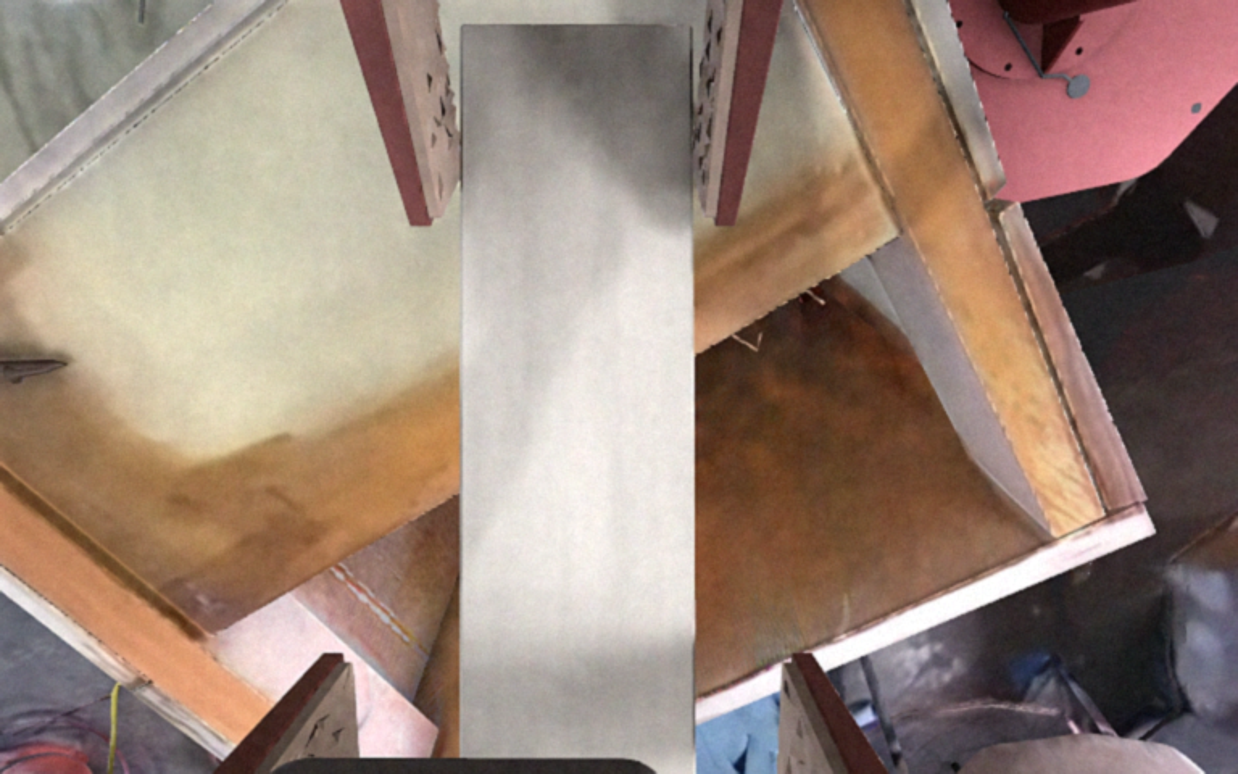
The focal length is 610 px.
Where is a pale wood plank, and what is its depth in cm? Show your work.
Position in the image: (621, 221)
Opposite edges: (459, 399), (694, 399)
Size in the image = 694 - 459 = 235 px
Physical size: about 4.5 cm
Distance = focal length * physical size / size in the image = 610 * 4.5 / 235 = 11.7 cm
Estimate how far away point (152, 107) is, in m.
0.186
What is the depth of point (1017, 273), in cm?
20.4
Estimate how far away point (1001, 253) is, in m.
0.197
